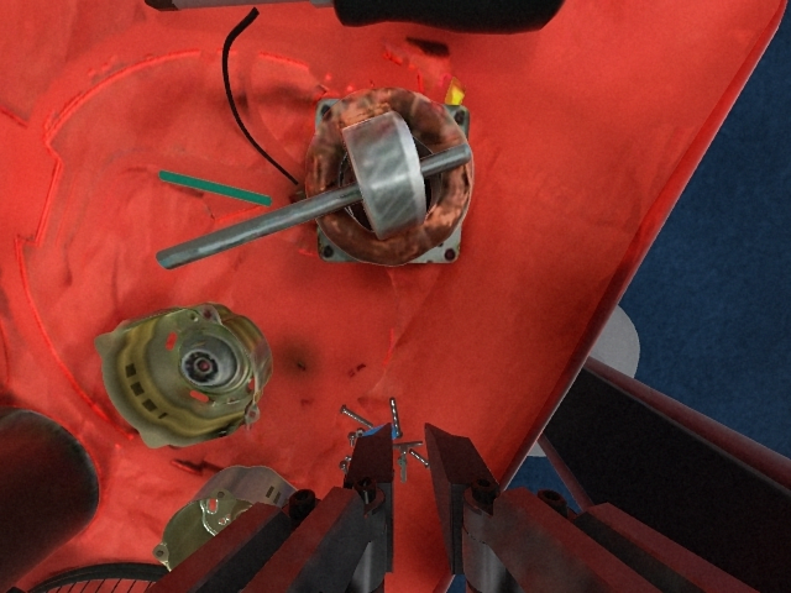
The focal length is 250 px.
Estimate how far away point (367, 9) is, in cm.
11.3
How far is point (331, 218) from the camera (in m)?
0.107
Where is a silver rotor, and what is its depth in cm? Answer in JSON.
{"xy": [392, 206], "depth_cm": 8.8}
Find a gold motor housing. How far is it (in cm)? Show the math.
Location: (137, 345)
Edges: (171, 306), (207, 440)
Size in the image = sqrt((207 - 171)^2 + (440 - 306)^2) = 139 px
True size: about 8.0 cm
Distance = focal length * true size / size in the image = 250 * 8.0 / 139 = 14.4 cm
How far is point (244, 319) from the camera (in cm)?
15.1
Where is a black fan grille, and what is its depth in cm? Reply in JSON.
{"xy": [153, 573], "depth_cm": 18.3}
